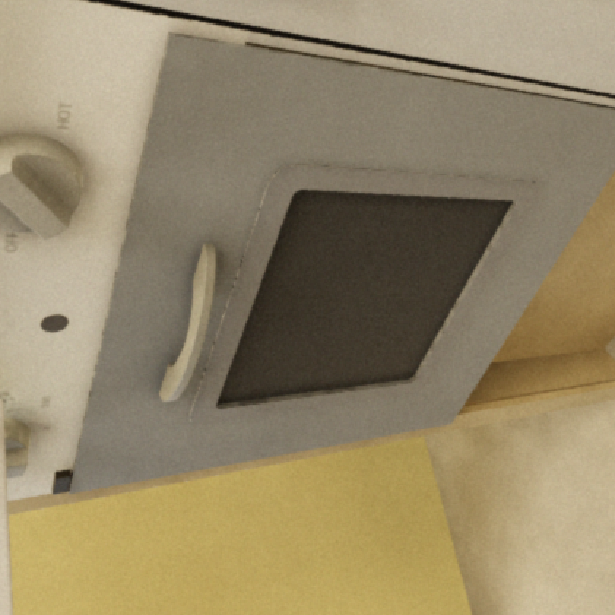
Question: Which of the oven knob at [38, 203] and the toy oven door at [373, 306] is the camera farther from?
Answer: toy oven door

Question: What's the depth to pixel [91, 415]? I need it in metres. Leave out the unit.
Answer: 0.439

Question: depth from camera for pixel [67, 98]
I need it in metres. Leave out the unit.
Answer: 0.288

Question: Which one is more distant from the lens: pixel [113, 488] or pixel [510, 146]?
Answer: pixel [113, 488]

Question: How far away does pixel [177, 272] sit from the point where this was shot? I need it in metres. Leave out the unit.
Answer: 0.376

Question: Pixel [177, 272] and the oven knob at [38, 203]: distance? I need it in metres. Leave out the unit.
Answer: 0.094

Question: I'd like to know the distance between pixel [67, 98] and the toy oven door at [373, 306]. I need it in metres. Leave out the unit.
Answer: 0.243

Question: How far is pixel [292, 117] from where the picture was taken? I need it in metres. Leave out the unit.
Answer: 0.326

